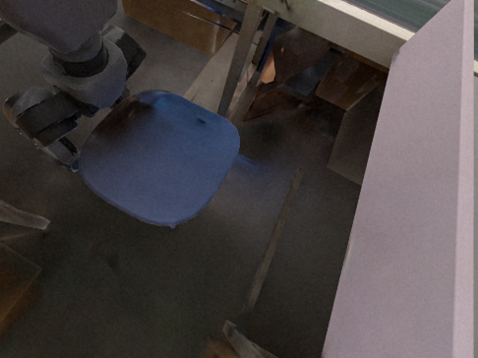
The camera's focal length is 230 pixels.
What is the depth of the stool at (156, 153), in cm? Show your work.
True size ~ 39.9 cm
Opposite edges: (100, 121), (218, 190)
Size in the image = sqrt((218 - 100)**2 + (190 - 121)**2) = 137 px
Depth = focal length * true size / size in the image = 230 * 39.9 / 137 = 67.0 cm
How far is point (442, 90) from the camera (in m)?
0.317
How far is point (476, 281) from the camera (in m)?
0.310
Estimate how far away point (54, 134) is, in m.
0.449
